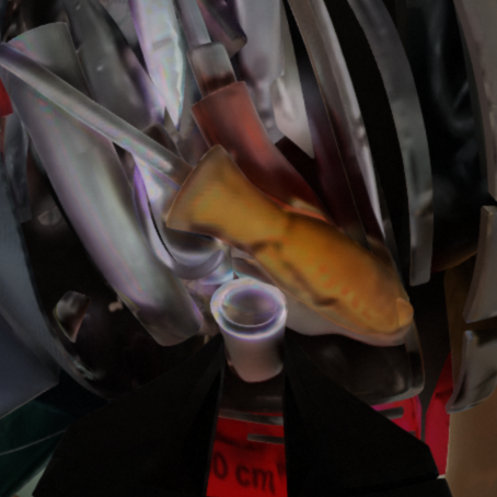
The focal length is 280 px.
**Question:** distance the orange screwdriver located at column 327, row 258 and the socket located at column 254, row 347
In centimeters, please. Use a full sentence.
**Answer:** The orange screwdriver located at column 327, row 258 and the socket located at column 254, row 347 sit about 4.8 cm from each other.

**Question:** Planning a pinch grasp on the socket located at column 254, row 347: how wide is it, in centimeters? Use a full sentence.
**Answer:** The physical width of the socket located at column 254, row 347 comes out to 2.2 cm.

**Question:** Do you think the socket located at column 254, row 347 or the orange screwdriver located at column 327, row 258 is closer to the camera? Use a full sentence.
**Answer:** From the camera's viewpoint, the closer of the socket located at column 254, row 347 and the orange screwdriver located at column 327, row 258 is the orange screwdriver.

